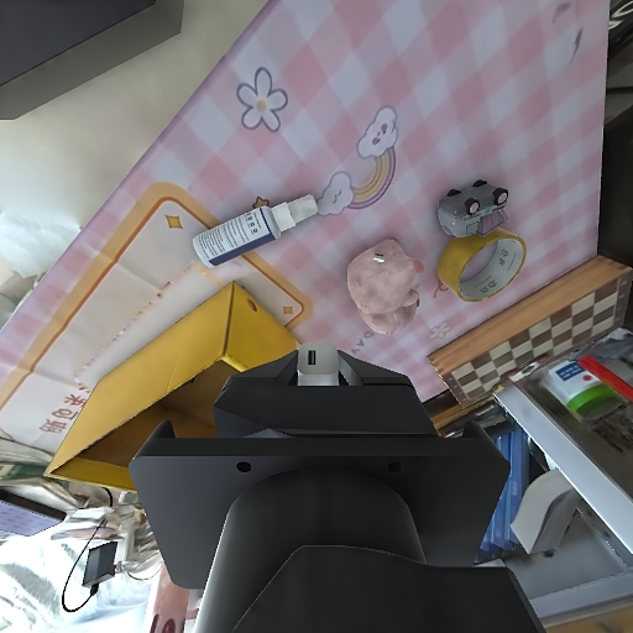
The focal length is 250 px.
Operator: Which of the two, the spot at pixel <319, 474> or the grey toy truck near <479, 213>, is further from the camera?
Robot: the grey toy truck near <479, 213>
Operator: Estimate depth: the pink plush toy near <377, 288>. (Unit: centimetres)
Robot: 24.6 cm.
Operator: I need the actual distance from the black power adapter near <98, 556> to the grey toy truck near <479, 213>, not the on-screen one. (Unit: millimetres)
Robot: Roughly 928 mm.
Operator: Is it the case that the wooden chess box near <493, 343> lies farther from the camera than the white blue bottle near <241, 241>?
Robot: Yes
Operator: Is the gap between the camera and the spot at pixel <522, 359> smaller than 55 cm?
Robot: Yes
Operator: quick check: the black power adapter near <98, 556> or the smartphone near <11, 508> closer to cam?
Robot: It looks like the smartphone is nearer.
